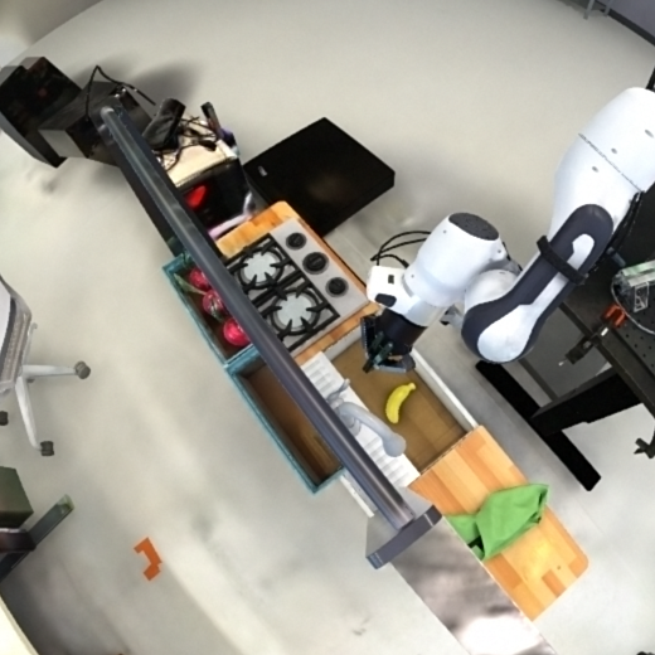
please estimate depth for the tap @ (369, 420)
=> The camera is 59.0 cm from the tap @ (369, 420).
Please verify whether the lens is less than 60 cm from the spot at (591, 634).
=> no
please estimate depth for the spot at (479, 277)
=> Roughly 55.8 cm from the viewpoint.
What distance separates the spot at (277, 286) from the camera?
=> Roughly 89.9 cm.
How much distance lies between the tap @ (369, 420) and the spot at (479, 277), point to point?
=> Just about 25.8 cm.
